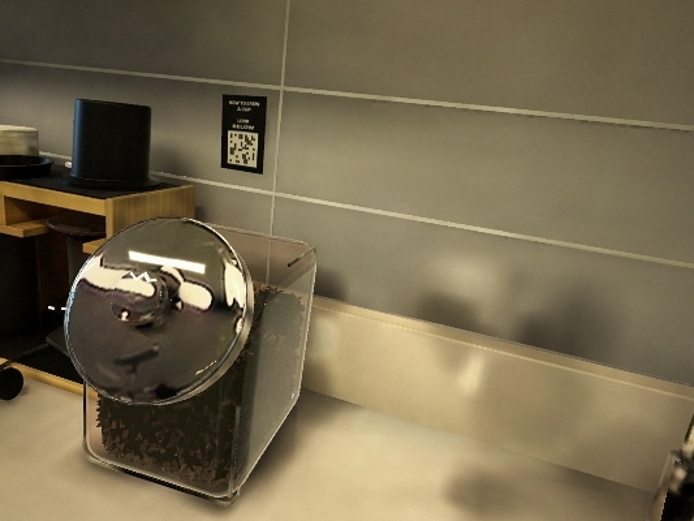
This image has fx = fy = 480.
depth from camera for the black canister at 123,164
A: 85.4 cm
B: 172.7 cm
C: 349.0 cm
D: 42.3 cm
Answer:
D
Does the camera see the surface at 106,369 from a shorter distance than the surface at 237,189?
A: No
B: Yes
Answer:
B
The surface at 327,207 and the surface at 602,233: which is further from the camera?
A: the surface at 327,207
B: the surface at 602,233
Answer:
A
